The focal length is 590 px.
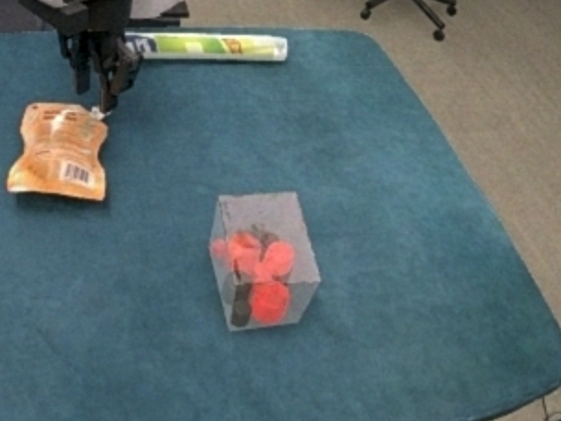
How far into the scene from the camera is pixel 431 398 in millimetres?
560

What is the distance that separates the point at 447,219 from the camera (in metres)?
0.740

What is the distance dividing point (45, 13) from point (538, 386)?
65.3 cm

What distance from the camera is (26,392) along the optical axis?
47.0 centimetres

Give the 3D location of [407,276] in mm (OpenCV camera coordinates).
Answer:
(144, 75, 660)

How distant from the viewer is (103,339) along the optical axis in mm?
525

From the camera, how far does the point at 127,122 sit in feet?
2.402

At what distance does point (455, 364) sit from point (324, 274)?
17.1 cm

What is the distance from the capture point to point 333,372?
558mm

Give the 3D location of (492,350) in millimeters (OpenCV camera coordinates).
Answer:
(234, 153, 615)

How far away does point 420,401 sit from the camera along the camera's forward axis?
0.554 m

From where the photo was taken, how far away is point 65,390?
0.481m

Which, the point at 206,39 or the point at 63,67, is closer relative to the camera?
the point at 63,67

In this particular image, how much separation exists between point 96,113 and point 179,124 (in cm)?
10.8

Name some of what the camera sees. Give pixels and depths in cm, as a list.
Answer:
- clear box (271, 276): 52.0 cm
- orange spout pouch (67, 147): 63.1 cm

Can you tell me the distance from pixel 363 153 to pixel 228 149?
0.183 meters
